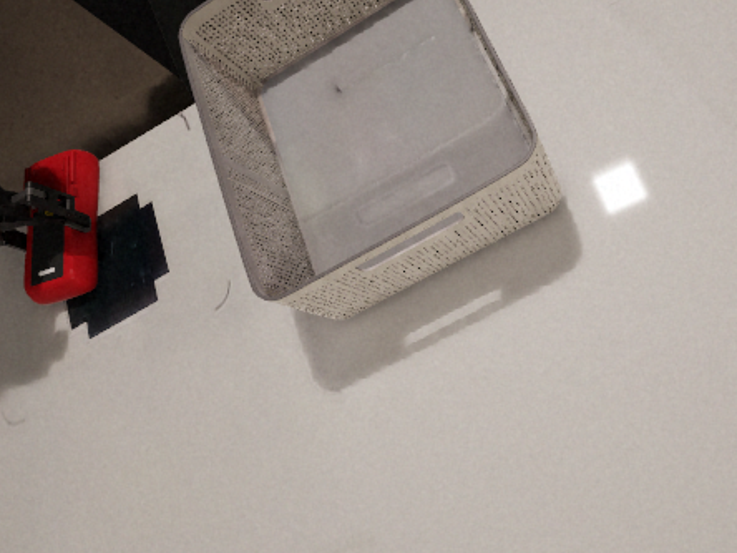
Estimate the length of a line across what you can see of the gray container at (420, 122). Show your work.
Real span: about 32.8 cm
Opposite edges: (217, 177), (487, 37)
Apparent span = sqrt((487 - 217)^2 + (177 - 37)^2) = 304 px
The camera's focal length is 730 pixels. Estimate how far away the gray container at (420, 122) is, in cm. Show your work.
Depth = focal length * real span / apparent span = 730 * 32.8 / 304 = 78.8 cm
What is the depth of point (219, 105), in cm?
79.5
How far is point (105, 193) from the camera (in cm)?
94.8
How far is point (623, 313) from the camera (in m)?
0.677
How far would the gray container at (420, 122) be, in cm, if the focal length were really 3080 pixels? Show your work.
Depth = focal length * real span / apparent span = 3080 * 32.8 / 304 = 332.3 cm
